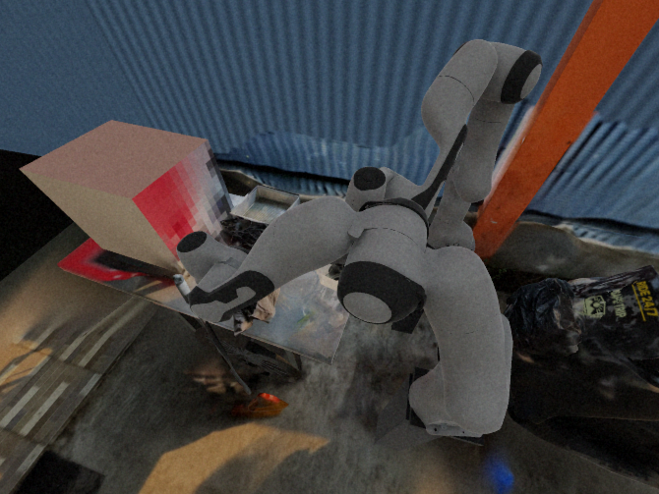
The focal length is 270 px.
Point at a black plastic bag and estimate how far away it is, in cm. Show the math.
Position in the image: (538, 314)
Edge pixels: (535, 282), (548, 357)
Size in the image = √((548 − 535)² + (357 − 282)²) = 76 px
True size ≈ 28.3 cm
Distance from the camera = focal length × true size / size in the image = 270 × 28.3 / 76 = 100.5 cm
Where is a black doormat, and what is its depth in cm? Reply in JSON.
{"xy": [77, 488], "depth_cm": 133.6}
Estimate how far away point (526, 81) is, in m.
0.60
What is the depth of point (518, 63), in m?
0.59
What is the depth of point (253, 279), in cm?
44.9
